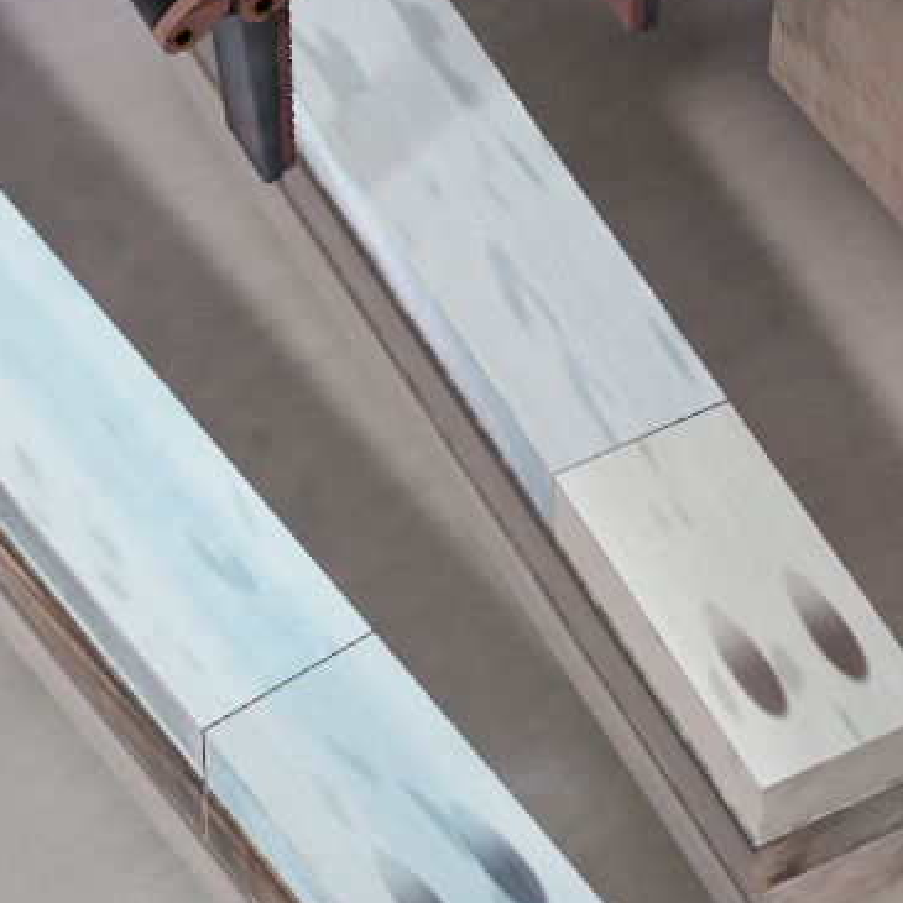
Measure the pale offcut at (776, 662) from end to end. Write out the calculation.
True span ~ 9.2 cm
Edges: (629, 443), (863, 793)
Span in pixels = sqrt((863 - 629)**2 + (793 - 443)**2) = 421 px
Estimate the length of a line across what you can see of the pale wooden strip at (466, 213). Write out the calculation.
True span ~ 4.6 cm
Edges: (383, 271), (553, 153)
Span in pixels = sqrt((553 - 383)**2 + (271 - 153)**2) = 207 px
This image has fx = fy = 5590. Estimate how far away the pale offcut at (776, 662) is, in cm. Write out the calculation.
Distance = focal length * true span / span in pixels = 5590 * 9.2 / 421 = 122.2 cm
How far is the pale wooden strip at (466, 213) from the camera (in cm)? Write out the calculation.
Distance = focal length * true span / span in pixels = 5590 * 4.6 / 207 = 124.2 cm
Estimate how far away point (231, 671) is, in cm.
115.9
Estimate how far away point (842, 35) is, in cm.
129.0
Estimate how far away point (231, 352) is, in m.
1.289
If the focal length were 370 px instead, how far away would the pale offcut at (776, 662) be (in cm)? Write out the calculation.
Distance = focal length * true span / span in pixels = 370 * 9.2 / 421 = 8.1 cm
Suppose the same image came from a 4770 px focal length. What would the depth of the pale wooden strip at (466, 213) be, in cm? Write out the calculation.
Distance = focal length * true span / span in pixels = 4770 * 4.6 / 207 = 106.0 cm
